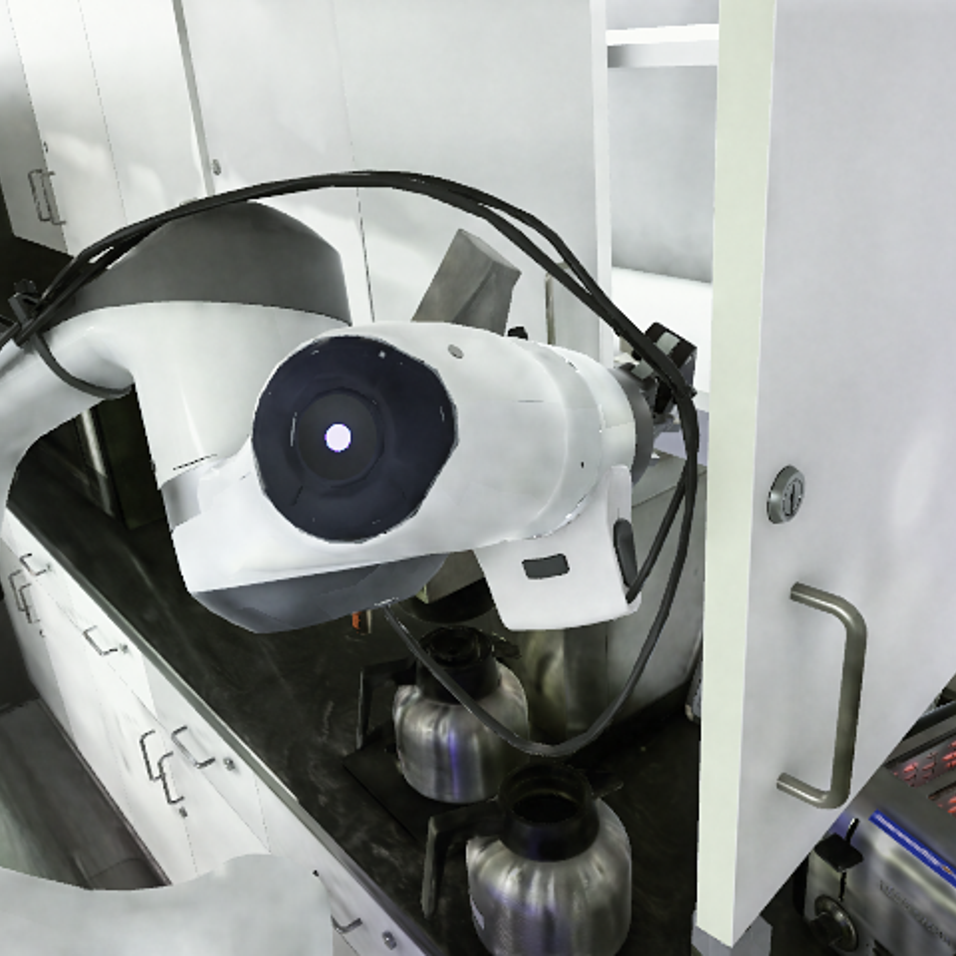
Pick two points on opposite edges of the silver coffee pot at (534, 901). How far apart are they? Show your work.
Physical size ≈ 19.9 cm
Edges: (426, 858), (630, 858)
Size in the image = 630 - 426 = 204 px
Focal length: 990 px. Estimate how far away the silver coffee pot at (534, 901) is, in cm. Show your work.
Distance = focal length * physical size / size in the image = 990 * 19.9 / 204 = 96.6 cm
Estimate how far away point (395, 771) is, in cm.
122.8
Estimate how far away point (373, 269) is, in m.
1.219
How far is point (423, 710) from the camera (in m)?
1.149
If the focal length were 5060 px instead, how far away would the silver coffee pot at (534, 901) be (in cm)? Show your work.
Distance = focal length * physical size / size in the image = 5060 * 19.9 / 204 = 493.6 cm
